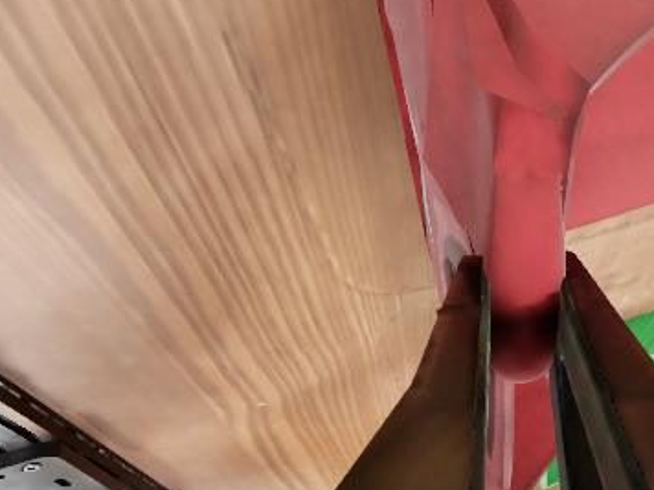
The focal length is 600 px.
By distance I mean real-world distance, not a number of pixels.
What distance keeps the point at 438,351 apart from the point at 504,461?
188mm

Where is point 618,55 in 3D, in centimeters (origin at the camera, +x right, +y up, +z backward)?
(5.0, 3.3, -9.3)

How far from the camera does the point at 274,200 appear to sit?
0.332 m

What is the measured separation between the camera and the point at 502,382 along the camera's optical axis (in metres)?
0.216

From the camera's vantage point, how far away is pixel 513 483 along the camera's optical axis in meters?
0.318

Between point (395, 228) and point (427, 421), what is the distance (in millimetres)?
306

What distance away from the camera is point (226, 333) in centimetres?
42.6

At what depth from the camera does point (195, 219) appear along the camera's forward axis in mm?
335

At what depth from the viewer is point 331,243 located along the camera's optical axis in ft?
1.209

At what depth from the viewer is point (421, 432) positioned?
0.205 feet

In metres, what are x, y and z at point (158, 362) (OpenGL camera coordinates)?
(-0.101, -0.073, -0.440)

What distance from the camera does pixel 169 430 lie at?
521 mm

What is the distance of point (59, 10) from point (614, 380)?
0.772ft

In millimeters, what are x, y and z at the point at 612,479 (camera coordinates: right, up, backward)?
(29, -24, -59)

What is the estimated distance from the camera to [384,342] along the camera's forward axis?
0.477 meters
